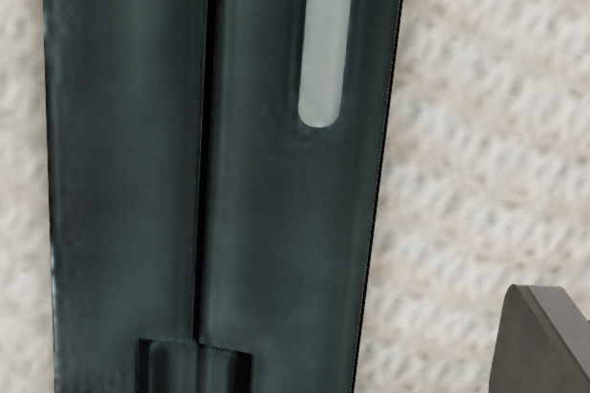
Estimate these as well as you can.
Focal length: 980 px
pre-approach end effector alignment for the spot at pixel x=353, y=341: 2.7 cm right and 2.2 cm down.
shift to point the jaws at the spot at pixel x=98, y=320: 2.4 cm left and 1.9 cm down.
